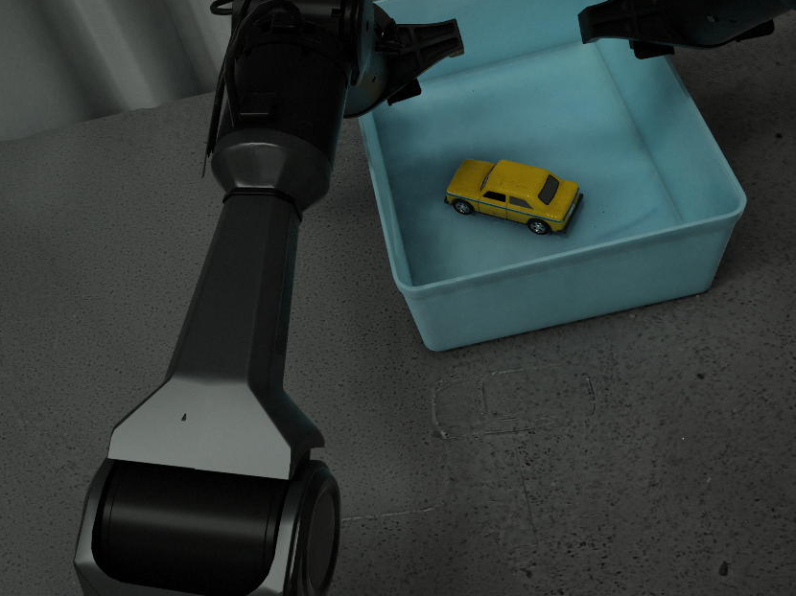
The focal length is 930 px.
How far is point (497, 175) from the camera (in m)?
0.74
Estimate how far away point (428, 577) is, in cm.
61.6
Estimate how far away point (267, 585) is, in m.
0.34
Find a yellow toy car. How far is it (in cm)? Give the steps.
Location: (532, 195)
Opposite edges: (452, 177), (576, 211)
Size in pixels = √((576 - 452)² + (211 - 177)²) = 129 px
Physical size ≈ 10.3 cm
Depth = focal length × physical size / size in pixels = 930 × 10.3 / 129 = 74.3 cm
